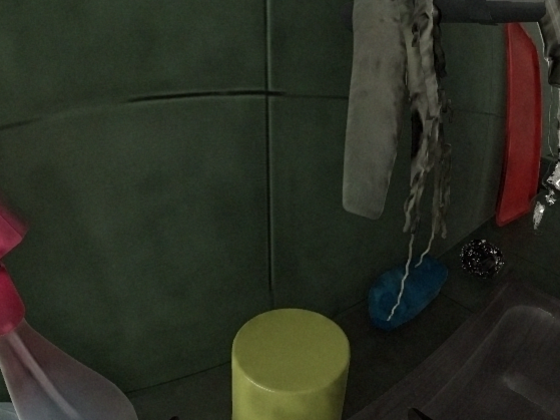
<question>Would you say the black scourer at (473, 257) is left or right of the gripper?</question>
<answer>Right.</answer>
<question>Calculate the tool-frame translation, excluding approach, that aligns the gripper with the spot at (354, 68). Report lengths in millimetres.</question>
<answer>Right: 38 mm, then up: 167 mm.</answer>
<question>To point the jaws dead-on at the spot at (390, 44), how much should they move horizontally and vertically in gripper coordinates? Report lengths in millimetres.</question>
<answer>Right: 56 mm, then up: 178 mm.</answer>
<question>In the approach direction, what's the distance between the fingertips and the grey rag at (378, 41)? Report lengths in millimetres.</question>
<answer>~43 mm.</answer>
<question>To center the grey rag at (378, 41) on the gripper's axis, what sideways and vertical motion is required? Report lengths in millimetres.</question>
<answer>Right: 50 mm, then up: 180 mm.</answer>
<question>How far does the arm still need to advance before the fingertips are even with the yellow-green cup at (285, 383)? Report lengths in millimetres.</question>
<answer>~13 mm.</answer>
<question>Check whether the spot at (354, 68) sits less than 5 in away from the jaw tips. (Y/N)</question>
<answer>N.</answer>
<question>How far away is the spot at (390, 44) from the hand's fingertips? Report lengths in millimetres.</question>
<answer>~190 mm.</answer>
